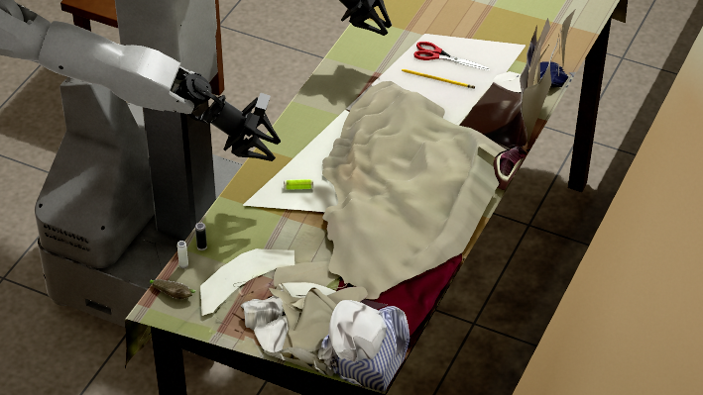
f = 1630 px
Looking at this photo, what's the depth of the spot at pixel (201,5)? Roughly 3.69 metres.
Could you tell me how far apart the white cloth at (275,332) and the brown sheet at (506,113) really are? Roughly 0.83 metres.
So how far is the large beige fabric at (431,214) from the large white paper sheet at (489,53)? Roughly 0.59 metres.
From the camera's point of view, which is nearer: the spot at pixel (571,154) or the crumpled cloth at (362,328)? The crumpled cloth at (362,328).
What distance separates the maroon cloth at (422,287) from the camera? Roughly 3.35 metres.
